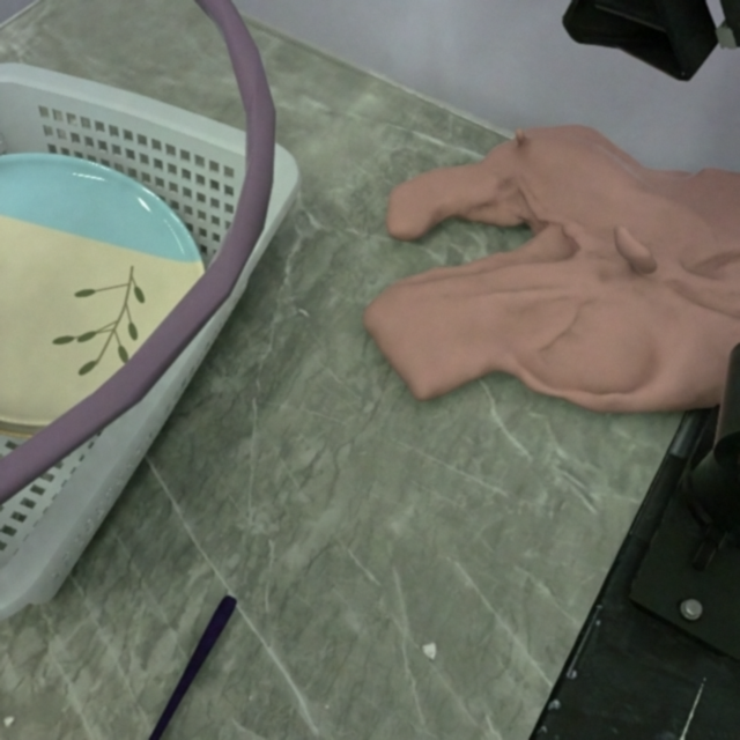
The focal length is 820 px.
| depth at the purple spoon near x=187, y=675 | 477mm. |
| depth at the surface at x=689, y=525 | 533mm. |
| depth at the surface at x=338, y=180 | 705mm. |
| depth at the surface at x=226, y=526 | 535mm. |
| depth at the surface at x=556, y=666 | 499mm. |
| depth at the surface at x=346, y=308 | 633mm. |
